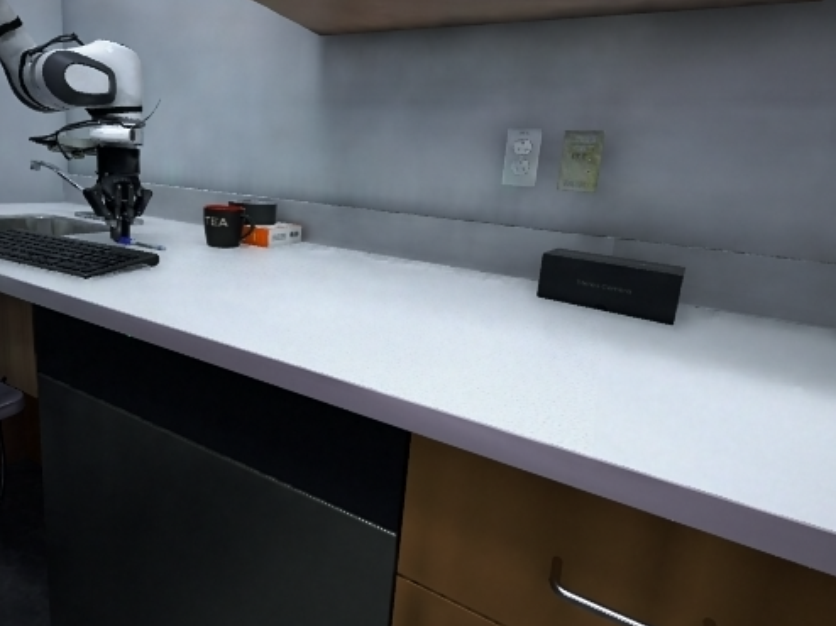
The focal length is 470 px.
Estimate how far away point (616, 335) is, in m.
0.62
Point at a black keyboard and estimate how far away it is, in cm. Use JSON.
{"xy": [36, 251], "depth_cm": 78.2}
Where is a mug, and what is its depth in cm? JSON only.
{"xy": [215, 217], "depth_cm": 99.4}
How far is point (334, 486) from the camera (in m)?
0.48
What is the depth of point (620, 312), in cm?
72.6
